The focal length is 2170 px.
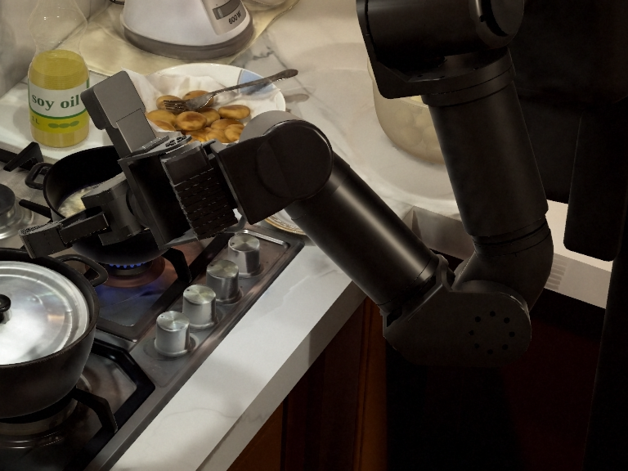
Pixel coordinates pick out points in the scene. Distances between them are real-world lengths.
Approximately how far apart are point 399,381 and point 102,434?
78.7cm

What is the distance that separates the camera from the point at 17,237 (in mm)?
2663

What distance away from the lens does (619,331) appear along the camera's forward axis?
2354mm

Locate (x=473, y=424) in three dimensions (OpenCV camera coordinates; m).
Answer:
(0.225, 0.268, 3.082)

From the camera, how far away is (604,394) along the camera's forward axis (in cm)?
240.8

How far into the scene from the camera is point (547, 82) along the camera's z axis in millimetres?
2164

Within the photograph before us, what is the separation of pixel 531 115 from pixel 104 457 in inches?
23.05

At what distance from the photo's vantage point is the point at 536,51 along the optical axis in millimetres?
2147

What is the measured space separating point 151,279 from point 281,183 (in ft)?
1.980

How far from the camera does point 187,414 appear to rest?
2.407 meters

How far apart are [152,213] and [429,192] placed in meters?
0.722

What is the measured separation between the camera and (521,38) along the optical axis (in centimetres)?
214.7

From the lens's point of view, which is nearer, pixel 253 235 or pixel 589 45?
pixel 589 45

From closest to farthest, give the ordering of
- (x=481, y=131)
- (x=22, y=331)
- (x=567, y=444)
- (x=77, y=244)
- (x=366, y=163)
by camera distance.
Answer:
(x=481, y=131), (x=22, y=331), (x=77, y=244), (x=366, y=163), (x=567, y=444)

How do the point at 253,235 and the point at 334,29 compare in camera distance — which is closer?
the point at 253,235

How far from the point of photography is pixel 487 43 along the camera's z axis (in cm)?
201.1

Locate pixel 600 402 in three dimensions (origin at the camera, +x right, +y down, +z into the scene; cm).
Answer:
(31.8, 18.6, 241.7)
